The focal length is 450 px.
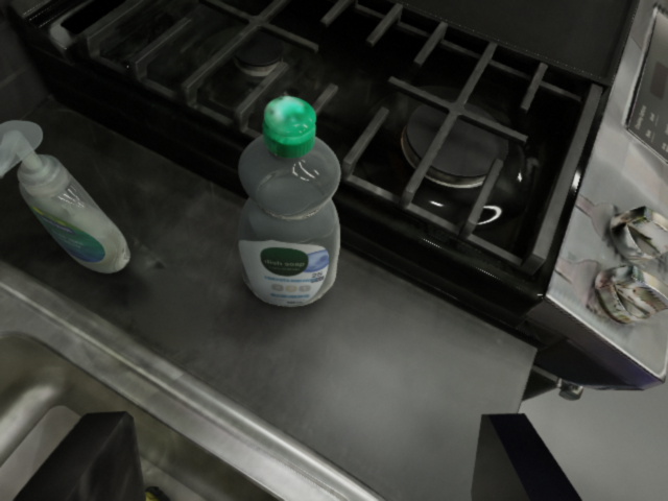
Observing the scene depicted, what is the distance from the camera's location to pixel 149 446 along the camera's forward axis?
47.6 centimetres

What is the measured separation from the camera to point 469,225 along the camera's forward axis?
37.9 centimetres

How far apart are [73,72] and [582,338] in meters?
0.557

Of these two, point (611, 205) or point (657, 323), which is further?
point (611, 205)

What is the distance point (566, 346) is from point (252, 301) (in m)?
0.298

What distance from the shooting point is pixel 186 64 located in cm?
51.8

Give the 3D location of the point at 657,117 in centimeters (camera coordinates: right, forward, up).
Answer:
(37.3, 52.0, 15.4)

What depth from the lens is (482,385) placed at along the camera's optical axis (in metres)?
0.417

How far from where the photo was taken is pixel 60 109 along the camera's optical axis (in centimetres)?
53.4

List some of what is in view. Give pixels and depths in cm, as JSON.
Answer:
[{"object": "soap bottle", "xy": [279, 268], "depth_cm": 36.4}, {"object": "clear soap dispenser", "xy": [76, 238], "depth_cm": 38.0}]

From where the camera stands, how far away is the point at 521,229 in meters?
0.441

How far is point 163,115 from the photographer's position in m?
0.444

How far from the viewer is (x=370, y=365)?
16.41 inches

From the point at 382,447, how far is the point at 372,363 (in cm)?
7.2

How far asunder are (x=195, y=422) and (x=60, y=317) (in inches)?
6.24

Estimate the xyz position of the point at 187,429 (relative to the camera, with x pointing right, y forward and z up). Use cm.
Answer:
(-12.2, 37.3, -14.8)

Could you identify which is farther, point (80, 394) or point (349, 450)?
point (80, 394)

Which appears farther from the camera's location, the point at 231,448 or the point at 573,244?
the point at 573,244
